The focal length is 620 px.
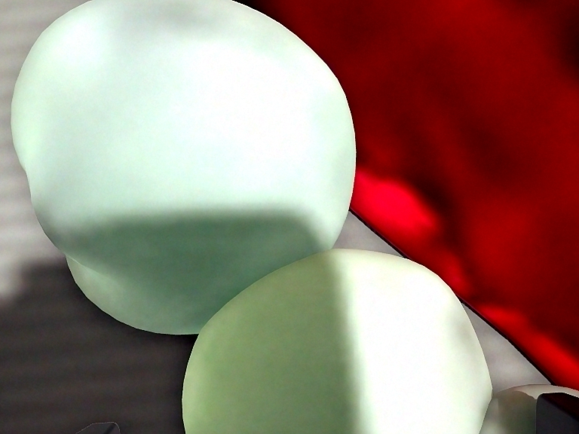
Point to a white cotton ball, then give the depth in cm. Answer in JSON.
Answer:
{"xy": [173, 104], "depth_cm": 11.3}

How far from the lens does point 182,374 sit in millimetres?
139

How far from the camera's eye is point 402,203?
137 millimetres

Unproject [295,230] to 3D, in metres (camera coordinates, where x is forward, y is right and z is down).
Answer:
(0.119, 0.001, 0.003)

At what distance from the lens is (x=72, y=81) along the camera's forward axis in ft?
0.38

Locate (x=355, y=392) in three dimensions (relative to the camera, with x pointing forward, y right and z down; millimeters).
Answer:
(106, 11, 30)

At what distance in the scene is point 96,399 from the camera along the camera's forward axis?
0.14m

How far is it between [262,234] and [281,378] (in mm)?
27

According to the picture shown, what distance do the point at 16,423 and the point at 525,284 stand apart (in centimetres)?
11.4

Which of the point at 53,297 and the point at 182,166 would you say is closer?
the point at 182,166

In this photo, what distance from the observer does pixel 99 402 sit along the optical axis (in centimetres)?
13.8

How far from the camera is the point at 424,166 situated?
13.5 centimetres

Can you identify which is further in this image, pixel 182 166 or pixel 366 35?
pixel 366 35

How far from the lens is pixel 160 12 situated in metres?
0.12

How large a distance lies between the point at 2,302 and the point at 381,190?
90 mm

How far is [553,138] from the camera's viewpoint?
12.6 cm

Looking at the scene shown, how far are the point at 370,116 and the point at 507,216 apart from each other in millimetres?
36
